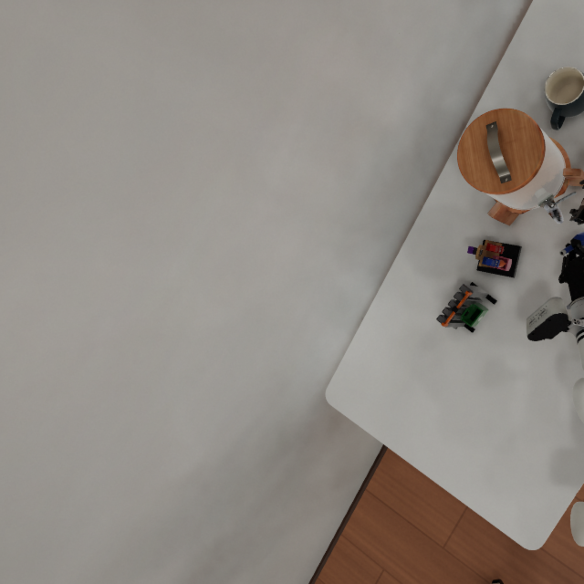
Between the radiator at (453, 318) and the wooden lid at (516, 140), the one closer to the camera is the wooden lid.
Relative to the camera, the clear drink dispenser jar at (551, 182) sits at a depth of 1.28 m.
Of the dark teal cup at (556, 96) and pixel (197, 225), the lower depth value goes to pixel (197, 225).
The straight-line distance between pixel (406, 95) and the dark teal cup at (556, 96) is 0.37 m.
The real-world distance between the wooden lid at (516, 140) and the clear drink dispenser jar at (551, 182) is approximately 0.14 m.
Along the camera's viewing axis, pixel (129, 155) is 0.86 m out.
